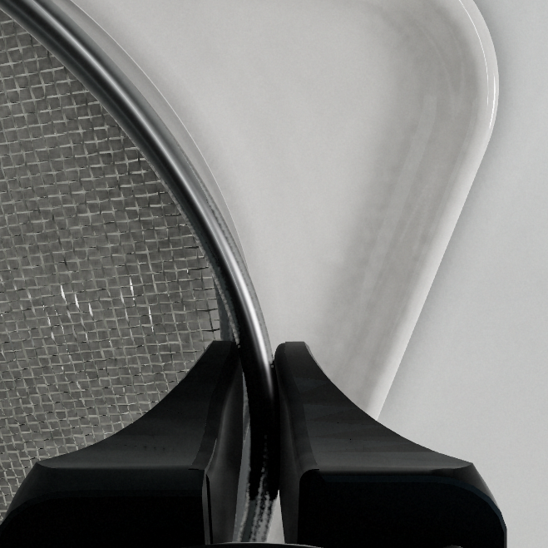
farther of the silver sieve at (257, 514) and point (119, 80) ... The silver sieve at (257, 514).
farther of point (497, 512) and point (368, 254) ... Point (368, 254).
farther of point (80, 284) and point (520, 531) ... Point (520, 531).
